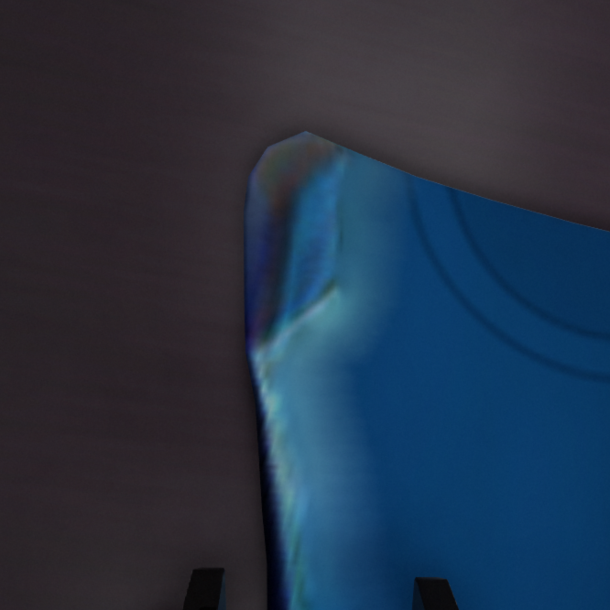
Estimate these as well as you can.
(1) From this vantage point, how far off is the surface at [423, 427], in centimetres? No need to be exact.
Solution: 20 centimetres
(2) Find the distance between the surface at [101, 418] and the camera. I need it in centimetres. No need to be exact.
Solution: 19 centimetres
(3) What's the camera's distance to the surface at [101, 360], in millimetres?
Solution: 198 millimetres
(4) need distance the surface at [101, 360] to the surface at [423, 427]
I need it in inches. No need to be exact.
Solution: 4 inches
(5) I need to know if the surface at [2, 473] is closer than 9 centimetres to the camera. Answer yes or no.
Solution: no
